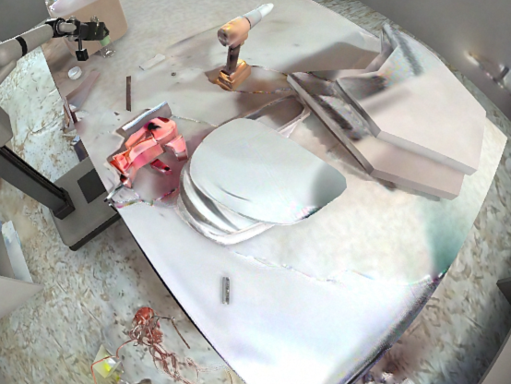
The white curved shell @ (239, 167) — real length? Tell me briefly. Measured along its longest side, the white curved shell @ (239, 167) is about 338 millimeters.
